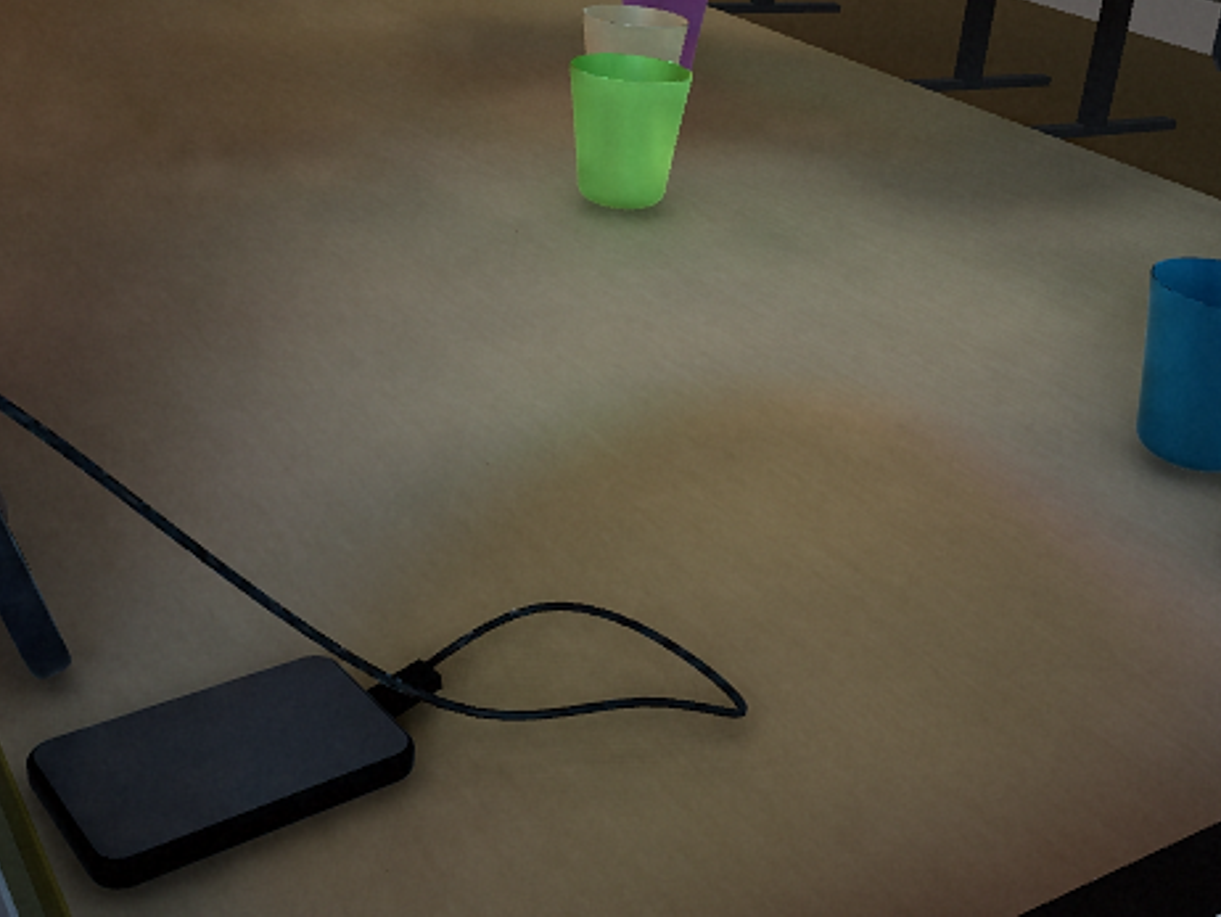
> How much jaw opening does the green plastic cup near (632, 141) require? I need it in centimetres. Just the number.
6.6
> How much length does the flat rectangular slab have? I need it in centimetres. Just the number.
9.6
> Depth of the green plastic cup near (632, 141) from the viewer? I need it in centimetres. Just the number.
94.3
